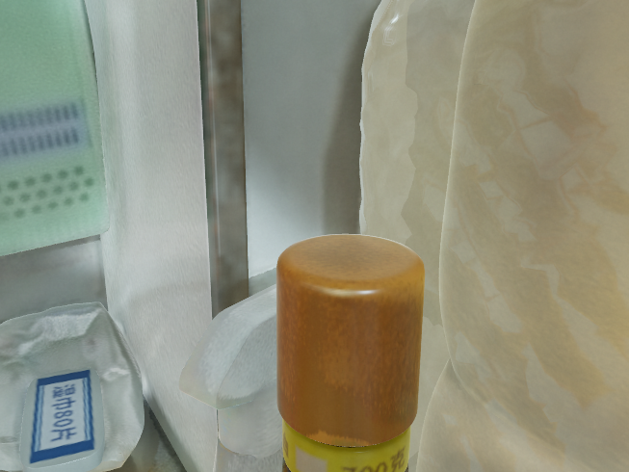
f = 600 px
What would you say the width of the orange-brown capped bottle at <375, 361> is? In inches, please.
roughly 1.2 inches
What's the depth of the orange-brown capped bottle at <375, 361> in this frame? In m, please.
roughly 0.120 meters
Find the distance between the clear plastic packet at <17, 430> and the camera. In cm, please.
roughly 45.5 centimeters
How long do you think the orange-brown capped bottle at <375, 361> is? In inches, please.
roughly 1.8 inches
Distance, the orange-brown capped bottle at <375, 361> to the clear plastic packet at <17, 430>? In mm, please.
roughly 428 millimeters
